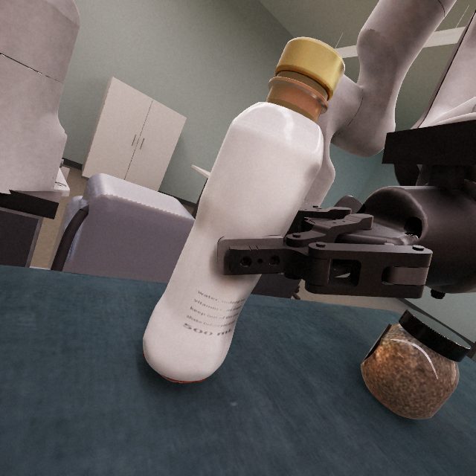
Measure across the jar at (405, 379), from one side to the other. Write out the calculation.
True size ≈ 7.8 cm
Edge pixels: (387, 407), (427, 347)
Size in pixels = √((427 - 387)² + (407 - 347)²) = 72 px
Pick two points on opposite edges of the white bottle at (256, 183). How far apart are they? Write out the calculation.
True size ≈ 19.7 cm
Edge pixels: (160, 375), (309, 78)
Size in pixels = √((309 - 160)² + (375 - 78)²) = 332 px
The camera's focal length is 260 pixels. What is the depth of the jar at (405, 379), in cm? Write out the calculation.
Depth = focal length × true size / size in pixels = 260 × 7.8 / 72 = 28.2 cm
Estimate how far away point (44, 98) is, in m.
0.303
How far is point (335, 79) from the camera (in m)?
0.146
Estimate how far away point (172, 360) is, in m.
0.166
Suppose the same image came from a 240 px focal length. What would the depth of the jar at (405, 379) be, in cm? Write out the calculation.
Depth = focal length × true size / size in pixels = 240 × 7.8 / 72 = 26.0 cm
